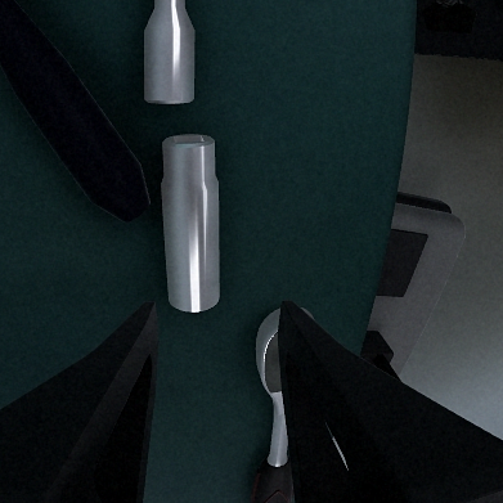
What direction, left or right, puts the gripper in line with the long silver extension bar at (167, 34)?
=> Left.
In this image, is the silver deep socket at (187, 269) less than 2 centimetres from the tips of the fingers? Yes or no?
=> No.
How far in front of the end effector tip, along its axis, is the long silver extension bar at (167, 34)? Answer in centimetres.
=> About 4.6 centimetres.
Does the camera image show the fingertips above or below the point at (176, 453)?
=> Above.
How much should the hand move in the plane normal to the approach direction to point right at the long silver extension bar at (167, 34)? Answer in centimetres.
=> Left by 1.6 centimetres and up by 7.2 centimetres.
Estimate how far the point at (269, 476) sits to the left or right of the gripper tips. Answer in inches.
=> Right by 1.3 inches.
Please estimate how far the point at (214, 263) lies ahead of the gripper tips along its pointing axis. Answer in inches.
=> About 1.5 inches.
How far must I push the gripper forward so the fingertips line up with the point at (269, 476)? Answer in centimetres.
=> About 2.9 centimetres.
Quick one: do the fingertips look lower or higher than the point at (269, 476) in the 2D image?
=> Higher.
